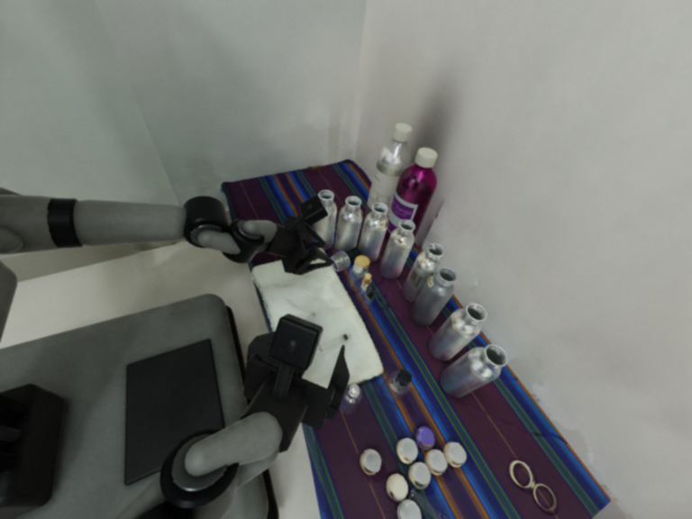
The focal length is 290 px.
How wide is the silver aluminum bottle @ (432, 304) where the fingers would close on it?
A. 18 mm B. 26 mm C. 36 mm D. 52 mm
D
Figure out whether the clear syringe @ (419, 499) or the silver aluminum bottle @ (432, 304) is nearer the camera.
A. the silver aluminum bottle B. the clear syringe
B
